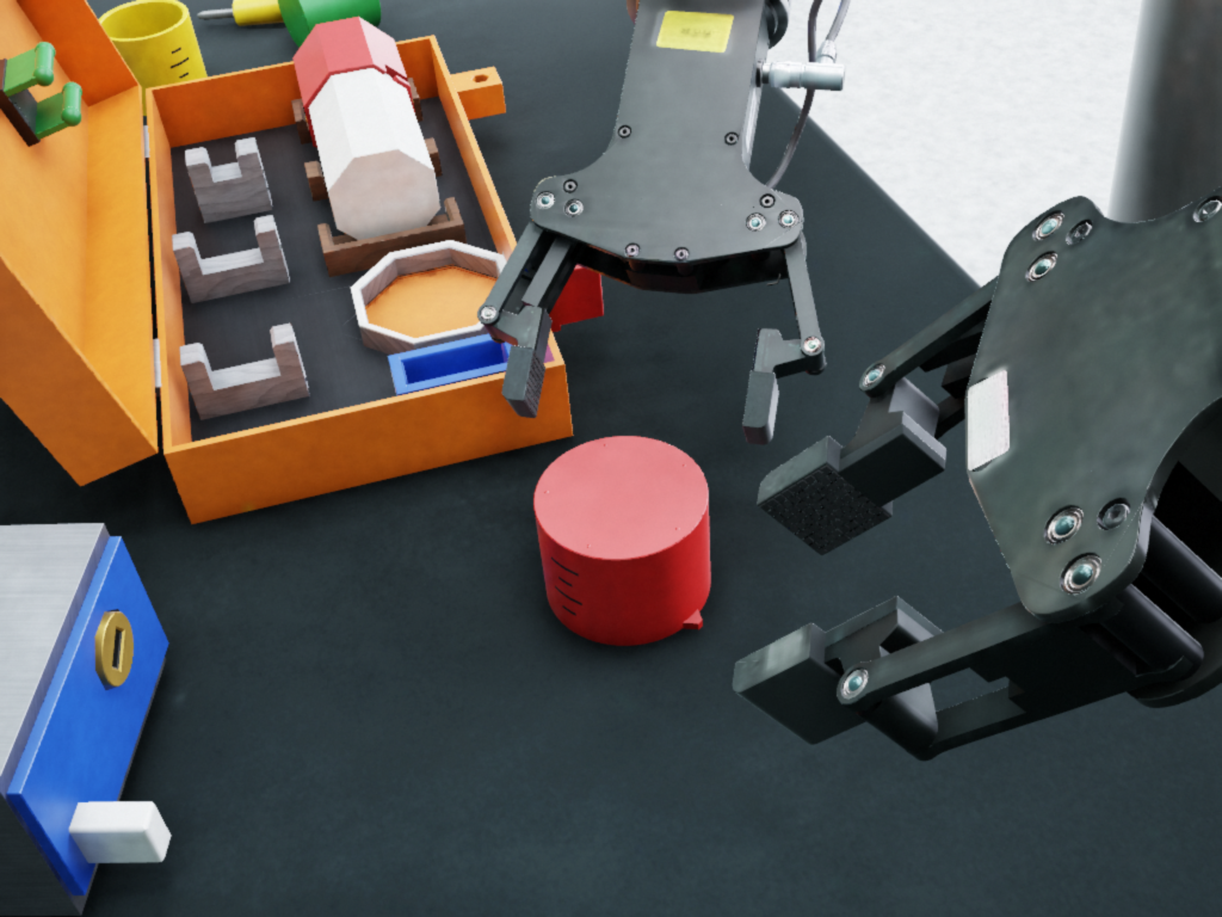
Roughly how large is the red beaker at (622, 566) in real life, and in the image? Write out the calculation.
Real span ≈ 6.9 cm
Edges: (619, 436), (625, 645)
Apparent span = √((625 − 619)² + (645 − 436)²) = 209 px
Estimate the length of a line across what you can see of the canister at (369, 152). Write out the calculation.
Real span ≈ 4.6 cm
Edges: (321, 164), (423, 140)
Apparent span = √((423 − 321)² + (164 − 140)²) = 105 px
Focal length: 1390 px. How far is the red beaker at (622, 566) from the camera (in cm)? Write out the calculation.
Distance = focal length × real span / apparent span = 1390 × 6.9 / 209 = 45.9 cm
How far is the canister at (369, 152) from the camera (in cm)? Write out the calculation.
Distance = focal length × real span / apparent span = 1390 × 4.6 / 105 = 60.9 cm
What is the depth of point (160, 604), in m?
0.48
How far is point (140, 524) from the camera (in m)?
0.51
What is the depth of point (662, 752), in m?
0.42
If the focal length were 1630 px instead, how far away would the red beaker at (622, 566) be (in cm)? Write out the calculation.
Distance = focal length × real span / apparent span = 1630 × 6.9 / 209 = 53.8 cm
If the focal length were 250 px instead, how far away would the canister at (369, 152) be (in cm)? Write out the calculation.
Distance = focal length × real span / apparent span = 250 × 4.6 / 105 = 11.0 cm
